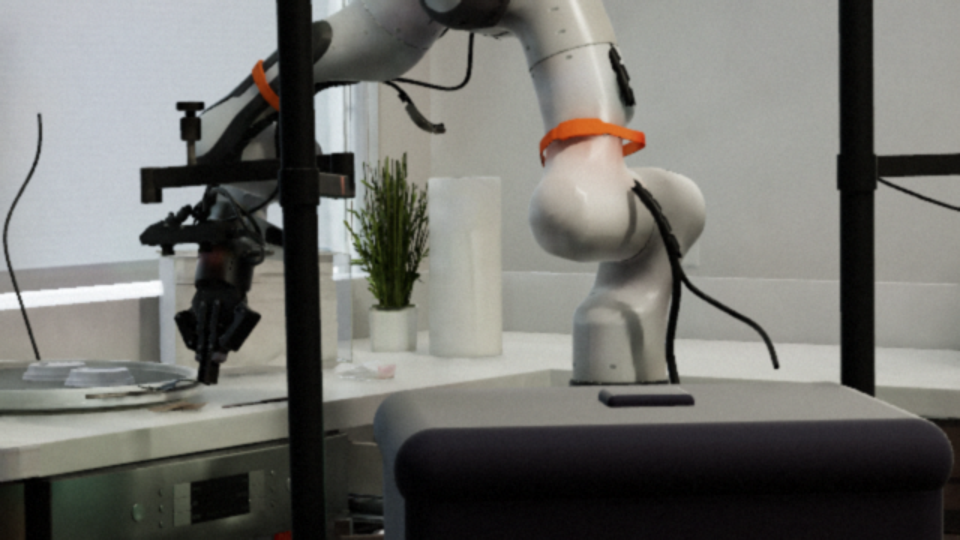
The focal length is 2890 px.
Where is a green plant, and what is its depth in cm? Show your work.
Position in the image: (396, 315)
Endpoints: (386, 156), (386, 352)
Size in the image = 352 - 156 = 196 px
True size ~ 31.1 cm
Depth = focal length * true size / size in the image = 2890 * 31.1 / 196 = 458.6 cm
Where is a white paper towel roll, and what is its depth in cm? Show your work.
Position in the image: (473, 215)
Endpoints: (464, 177), (466, 358)
Size in the image = sqrt((466 - 464)**2 + (358 - 177)**2) = 181 px
True size ~ 27.9 cm
Depth = focal length * true size / size in the image = 2890 * 27.9 / 181 = 445.5 cm
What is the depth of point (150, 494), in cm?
348.6
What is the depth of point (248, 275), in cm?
370.3
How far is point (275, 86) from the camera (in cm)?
356.1
